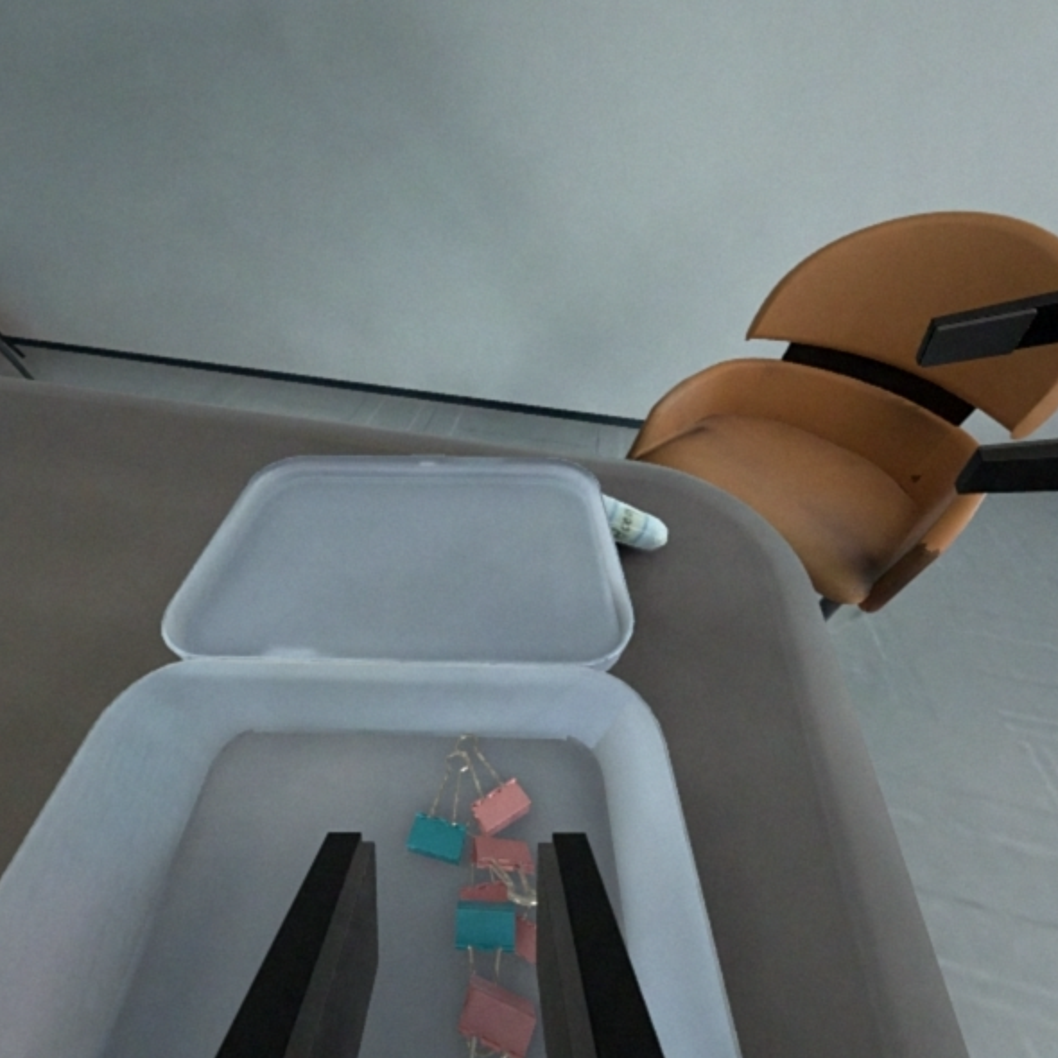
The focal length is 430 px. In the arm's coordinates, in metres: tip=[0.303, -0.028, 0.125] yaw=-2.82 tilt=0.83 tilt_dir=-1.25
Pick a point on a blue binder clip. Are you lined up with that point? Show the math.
Blue binder clip: pixel (483, 933)
Spot straight below the gripper: (469, 911)
Error right in the picture ≈ 0.005 m
Error up in the picture ≈ -0.006 m
Picture right, in the arm's axes = (cos(yaw), sin(yaw)) = (cos(-2.82), sin(-2.82)) = (-0.949, -0.316)
Picture up, in the arm's axes = (-sin(yaw), cos(yaw)) = (0.316, -0.949)
Move = error right × picture right + error up × picture up = 0.005 × (-0.949, -0.316) + (-0.006) × (0.316, -0.949) = (-0.007, 0.004) m
Target = tip + move = (0.303, -0.028) + (-0.007, 0.004) = (0.296, -0.024) m
Length of the move = √((-0.007)² + 0.004²) = 0.008 m
Lined up (within 0.02 m)? 0.008 < 0.02, so yes
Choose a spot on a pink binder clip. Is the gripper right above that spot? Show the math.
Pink binder clip: pixel (495, 1024)
Spot straight below the gripper: (469, 911)
Error right in the picture ≈ 0.010 m
Error up in the picture ≈ -0.031 m
Picture right, in the arm's axes = (cos(yaw), sin(yaw)) = (cos(-2.82), sin(-2.82)) = (-0.949, -0.316)
Picture up, in the arm's axes = (-sin(yaw), cos(yaw)) = (0.316, -0.949)
Move = error right × picture right + error up × picture up = 0.010 × (-0.949, -0.316) + (-0.031) × (0.316, -0.949) = (-0.019, 0.026) m
Target = tip + move = (0.303, -0.028) + (-0.019, 0.026) = (0.284, -0.002) m
Length of the move = √((-0.019)² + 0.026²) = 0.032 m
Lined up (within 0.02 m)? 0.032 ≥ 0.02, so no
